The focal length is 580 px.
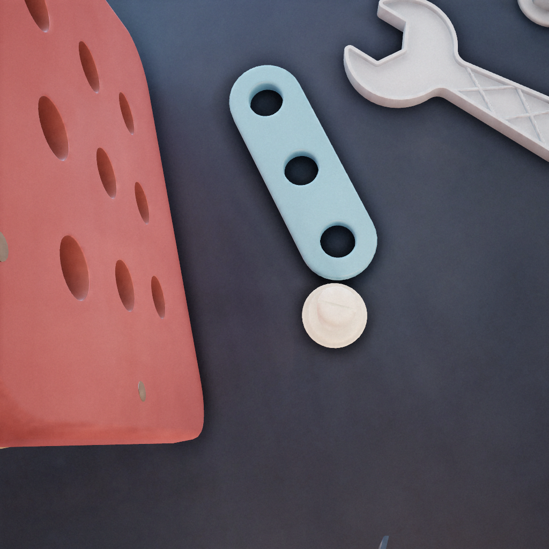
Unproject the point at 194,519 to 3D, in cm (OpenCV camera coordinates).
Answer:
(-3.3, 10.0, 23.6)

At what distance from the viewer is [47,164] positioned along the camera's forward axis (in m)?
0.131

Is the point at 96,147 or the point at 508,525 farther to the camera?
the point at 508,525

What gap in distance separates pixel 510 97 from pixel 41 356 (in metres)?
0.217

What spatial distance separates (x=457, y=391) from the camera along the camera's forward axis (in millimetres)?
235

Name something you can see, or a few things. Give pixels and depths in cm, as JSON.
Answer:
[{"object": "white plastic bolt", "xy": [326, 311], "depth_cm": 19.4}, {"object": "white plastic wrench", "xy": [398, 76], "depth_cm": 25.0}, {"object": "light blue plastic strip", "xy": [311, 213], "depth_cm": 24.3}]

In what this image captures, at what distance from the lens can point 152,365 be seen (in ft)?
0.586

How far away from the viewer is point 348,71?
0.253 meters

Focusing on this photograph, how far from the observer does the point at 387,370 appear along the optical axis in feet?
0.783

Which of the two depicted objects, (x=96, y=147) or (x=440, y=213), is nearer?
(x=96, y=147)

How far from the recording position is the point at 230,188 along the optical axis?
256mm

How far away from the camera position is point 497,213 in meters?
0.244

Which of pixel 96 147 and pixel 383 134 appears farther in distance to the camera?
pixel 383 134

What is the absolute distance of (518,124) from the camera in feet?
0.796

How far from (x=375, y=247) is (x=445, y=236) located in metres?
0.032

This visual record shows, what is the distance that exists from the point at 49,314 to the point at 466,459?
0.180 metres

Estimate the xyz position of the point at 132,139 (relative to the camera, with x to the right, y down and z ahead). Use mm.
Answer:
(-52, -50, 213)

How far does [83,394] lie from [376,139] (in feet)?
0.580
